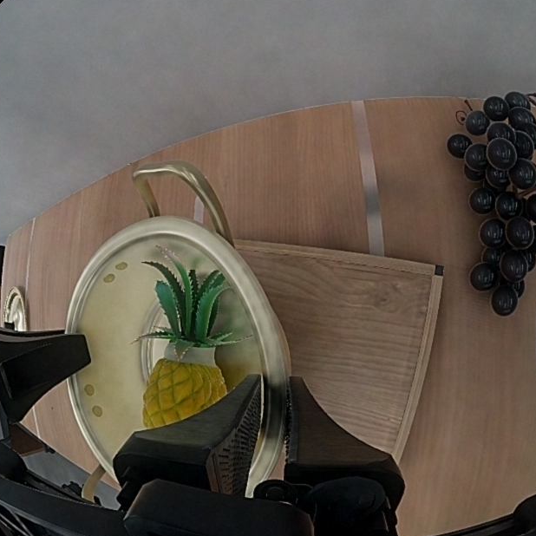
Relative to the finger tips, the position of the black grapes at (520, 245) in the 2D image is higher.
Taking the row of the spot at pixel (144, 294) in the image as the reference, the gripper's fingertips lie below it.
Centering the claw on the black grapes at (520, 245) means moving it 15 centimeters right and 7 centimeters up.
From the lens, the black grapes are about 14 centimeters away.
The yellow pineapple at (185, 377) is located 6 centimeters from the end effector's fingertips.
